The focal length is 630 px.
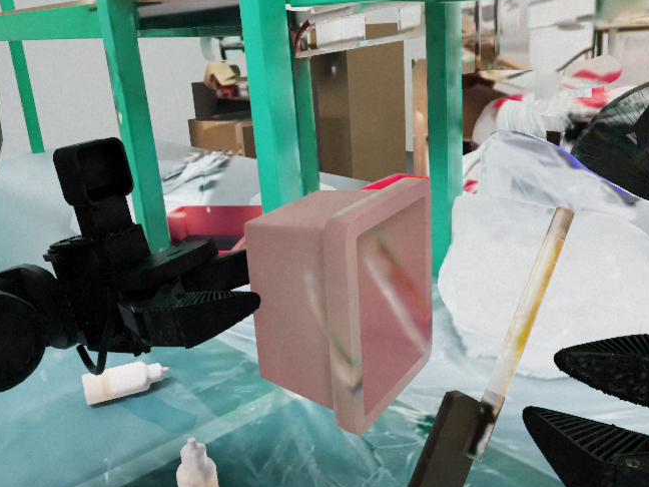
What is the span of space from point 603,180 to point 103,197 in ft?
2.877

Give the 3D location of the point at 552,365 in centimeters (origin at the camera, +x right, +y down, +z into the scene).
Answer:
(30.3, 16.2, 83.4)

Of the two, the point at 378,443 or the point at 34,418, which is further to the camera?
the point at 34,418

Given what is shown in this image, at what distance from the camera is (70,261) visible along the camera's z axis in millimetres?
540

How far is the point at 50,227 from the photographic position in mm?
1598

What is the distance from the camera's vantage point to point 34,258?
4.551ft

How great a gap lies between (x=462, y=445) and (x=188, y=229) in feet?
3.525

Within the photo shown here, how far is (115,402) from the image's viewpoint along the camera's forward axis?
2.703 feet

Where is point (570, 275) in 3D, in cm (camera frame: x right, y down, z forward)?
(36.3, 4.7, 92.4)

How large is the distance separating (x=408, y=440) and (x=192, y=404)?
0.913 ft

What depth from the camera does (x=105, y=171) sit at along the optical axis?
521mm

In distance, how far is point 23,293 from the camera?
0.579 metres

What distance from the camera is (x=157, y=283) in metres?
0.462

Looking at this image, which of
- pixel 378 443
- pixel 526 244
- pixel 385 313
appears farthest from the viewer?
pixel 526 244

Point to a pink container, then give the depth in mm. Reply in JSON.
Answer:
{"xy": [317, 260], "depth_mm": 353}

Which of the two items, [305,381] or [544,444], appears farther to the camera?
[305,381]

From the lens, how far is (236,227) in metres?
1.439

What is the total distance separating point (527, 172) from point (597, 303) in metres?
0.286
